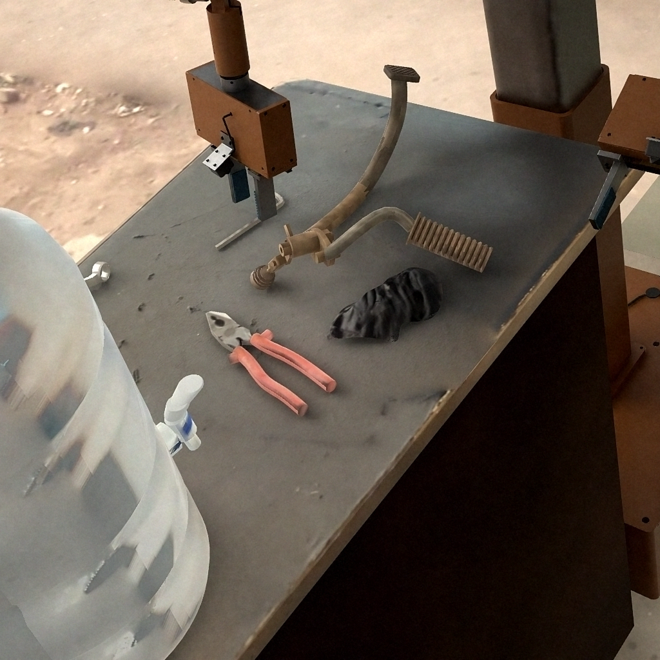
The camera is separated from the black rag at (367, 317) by 135 centimetres.
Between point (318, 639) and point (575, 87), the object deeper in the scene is point (575, 87).
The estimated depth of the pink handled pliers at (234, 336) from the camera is 140 centimetres.
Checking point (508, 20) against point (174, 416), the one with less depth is point (174, 416).
